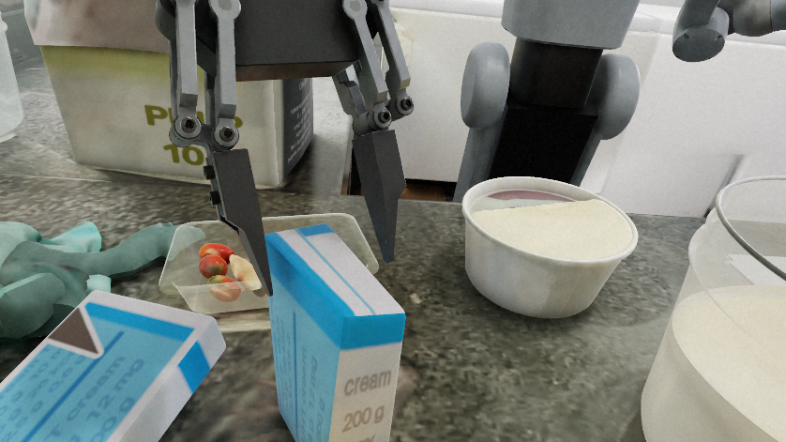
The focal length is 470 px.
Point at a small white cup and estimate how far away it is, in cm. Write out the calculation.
Pixel: (526, 264)
Endpoints: (465, 247), (634, 247)
Apparent size = 634 - 465 = 169 px
Real size ≈ 12.4 cm
Depth = focal length · real size / apparent size = 470 · 12.4 / 169 = 34.5 cm
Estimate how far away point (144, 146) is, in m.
0.505
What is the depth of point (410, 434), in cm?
27.6
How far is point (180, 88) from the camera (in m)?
0.163
